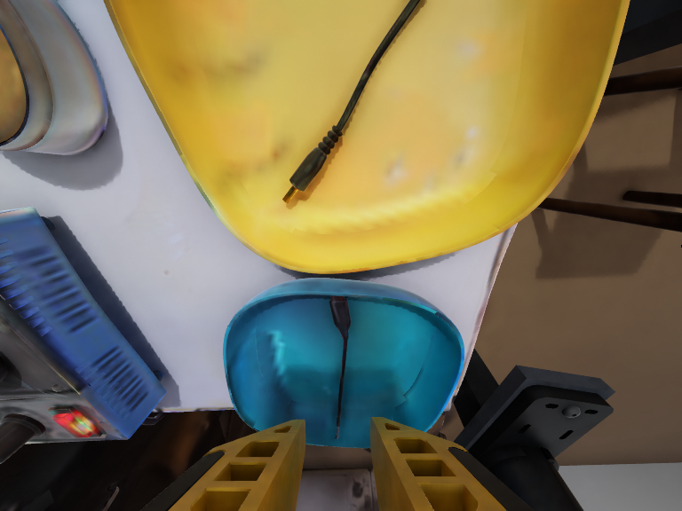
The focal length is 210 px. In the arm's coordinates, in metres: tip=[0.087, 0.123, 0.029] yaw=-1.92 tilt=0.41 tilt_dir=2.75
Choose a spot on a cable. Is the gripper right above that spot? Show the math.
Cable: pixel (343, 317)
Where the gripper would land: (341, 334)
Error right in the image ≈ 0.001 m
Error up in the image ≈ 0.018 m
Image right, in the arm's axes = (cos(yaw), sin(yaw)) = (cos(-1.92), sin(-1.92)) = (-0.342, -0.940)
Image up, in the arm's axes = (-sin(yaw), cos(yaw)) = (0.940, -0.342)
Move = error right × image right + error up × image up = 0.001 × (-0.342, -0.940) + 0.018 × (0.940, -0.342) = (0.017, -0.007) m
New position = tip + move = (0.087, 0.123) + (0.017, -0.007) = (0.104, 0.116) m
Length of the move = √(0.017² + (-0.007)²) = 0.018 m
Lined up (within 0.02 m)? 0.018 < 0.02, so yes
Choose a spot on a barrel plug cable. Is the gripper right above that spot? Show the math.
Barrel plug cable: pixel (325, 149)
Where the gripper would land: (341, 334)
Error right in the image ≈ -0.007 m
Error up in the image ≈ 0.112 m
Image right, in the arm's axes = (cos(yaw), sin(yaw)) = (cos(-1.92), sin(-1.92)) = (-0.342, -0.940)
Image up, in the arm's axes = (-sin(yaw), cos(yaw)) = (0.940, -0.342)
Move = error right × image right + error up × image up = -0.007 × (-0.342, -0.940) + 0.112 × (0.940, -0.342) = (0.108, -0.032) m
New position = tip + move = (0.087, 0.123) + (0.108, -0.032) = (0.195, 0.091) m
Length of the move = √(0.108² + (-0.032)²) = 0.113 m
Lined up (within 0.02 m)? 0.113 ≥ 0.02, so no
